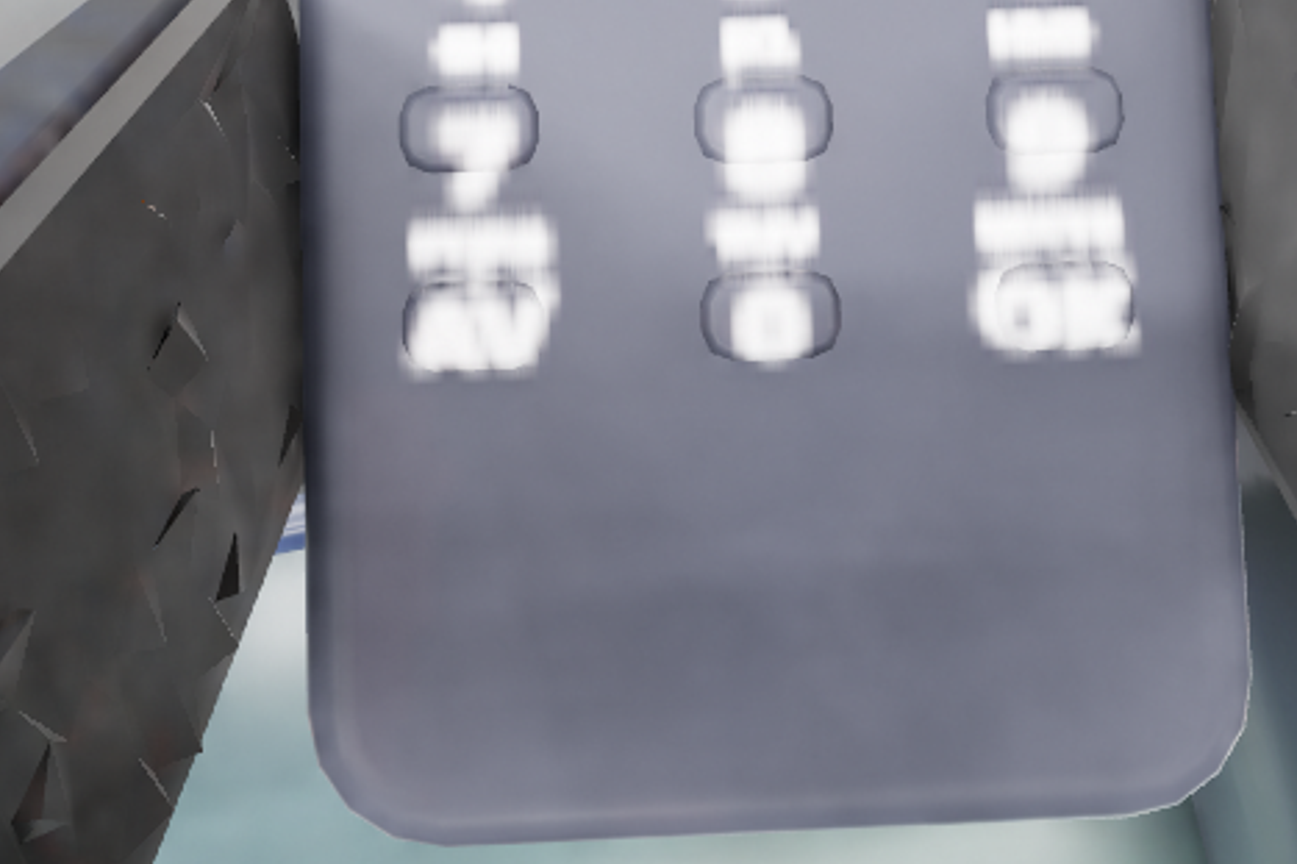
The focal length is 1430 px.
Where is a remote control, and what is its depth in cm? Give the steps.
Location: (581, 23)
Opposite edges: (300, 158), (1218, 146)
Size in the image = √((1218 - 300)² + (158 - 146)²) = 918 px
True size ≈ 4.7 cm
Depth = focal length × true size / size in the image = 1430 × 4.7 / 918 = 7.3 cm
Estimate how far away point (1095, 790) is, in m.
0.071
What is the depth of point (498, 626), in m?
0.071
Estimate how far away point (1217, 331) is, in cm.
7.3
